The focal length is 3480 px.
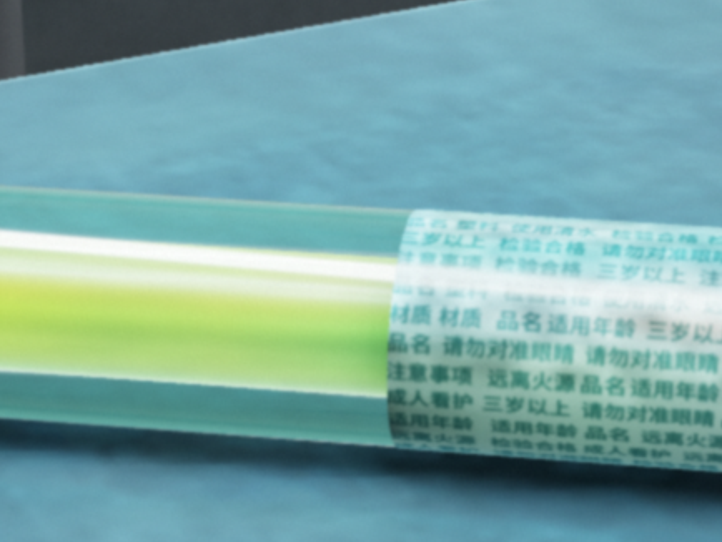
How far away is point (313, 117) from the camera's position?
530mm

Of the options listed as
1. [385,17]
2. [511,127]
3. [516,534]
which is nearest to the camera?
[516,534]

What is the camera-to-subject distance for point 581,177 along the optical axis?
0.508m

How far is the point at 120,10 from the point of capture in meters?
0.659

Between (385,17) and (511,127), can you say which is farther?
(385,17)

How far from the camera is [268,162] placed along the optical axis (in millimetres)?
514

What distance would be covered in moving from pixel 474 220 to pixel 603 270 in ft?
0.060

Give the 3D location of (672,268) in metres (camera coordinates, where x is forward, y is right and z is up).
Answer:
(0.408, 0.036, 0.000)

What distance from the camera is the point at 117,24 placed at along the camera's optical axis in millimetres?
660

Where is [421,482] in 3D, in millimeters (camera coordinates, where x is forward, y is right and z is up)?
(423, 7, -26)

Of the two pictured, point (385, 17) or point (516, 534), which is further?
point (385, 17)

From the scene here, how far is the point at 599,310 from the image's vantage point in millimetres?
407

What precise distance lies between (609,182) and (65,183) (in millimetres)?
79

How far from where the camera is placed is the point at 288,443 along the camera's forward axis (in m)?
0.433

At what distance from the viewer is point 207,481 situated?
42.4 cm

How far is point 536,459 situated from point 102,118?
128mm

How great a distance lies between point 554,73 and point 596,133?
0.025m

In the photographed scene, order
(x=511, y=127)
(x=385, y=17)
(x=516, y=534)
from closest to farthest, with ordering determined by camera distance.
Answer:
1. (x=516, y=534)
2. (x=511, y=127)
3. (x=385, y=17)

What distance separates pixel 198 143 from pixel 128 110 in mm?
18

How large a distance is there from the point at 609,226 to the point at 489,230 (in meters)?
0.014

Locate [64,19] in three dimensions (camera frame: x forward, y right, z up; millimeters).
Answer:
(655, -56, 47)

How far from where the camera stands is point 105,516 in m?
0.416
